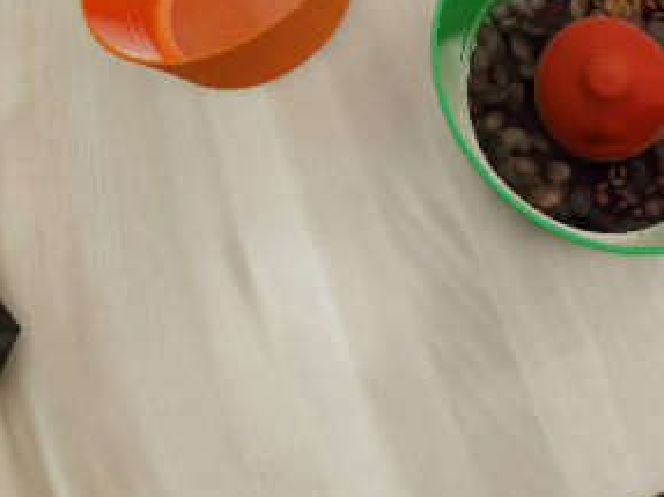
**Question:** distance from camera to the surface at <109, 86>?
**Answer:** Roughly 22.6 cm

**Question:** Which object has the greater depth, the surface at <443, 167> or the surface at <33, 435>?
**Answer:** The surface at <33, 435>

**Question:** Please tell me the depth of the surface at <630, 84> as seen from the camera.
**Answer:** Roughly 11.6 cm

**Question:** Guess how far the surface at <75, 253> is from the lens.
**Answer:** Roughly 21.9 cm

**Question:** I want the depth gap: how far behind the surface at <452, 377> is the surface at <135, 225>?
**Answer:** Roughly 3.7 cm

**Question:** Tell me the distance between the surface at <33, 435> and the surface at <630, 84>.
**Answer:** Roughly 27.5 cm

